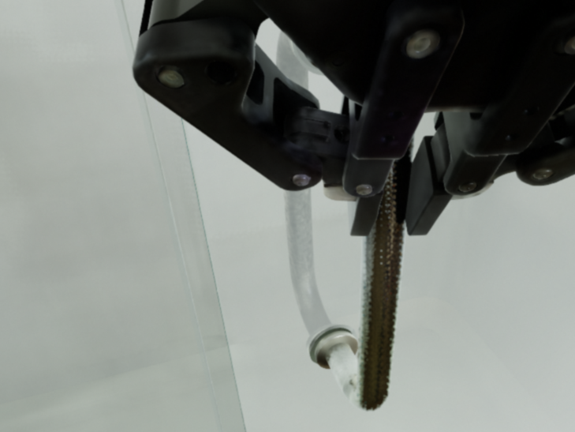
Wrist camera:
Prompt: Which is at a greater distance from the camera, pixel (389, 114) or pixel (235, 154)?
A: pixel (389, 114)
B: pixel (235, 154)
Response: B

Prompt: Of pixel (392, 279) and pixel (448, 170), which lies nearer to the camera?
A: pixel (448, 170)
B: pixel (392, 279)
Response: A

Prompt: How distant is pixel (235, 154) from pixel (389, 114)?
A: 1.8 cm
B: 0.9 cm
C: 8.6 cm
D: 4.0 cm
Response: D

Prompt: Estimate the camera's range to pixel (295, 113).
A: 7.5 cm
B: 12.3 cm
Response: B

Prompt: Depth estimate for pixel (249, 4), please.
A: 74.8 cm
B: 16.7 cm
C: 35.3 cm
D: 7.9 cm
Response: D

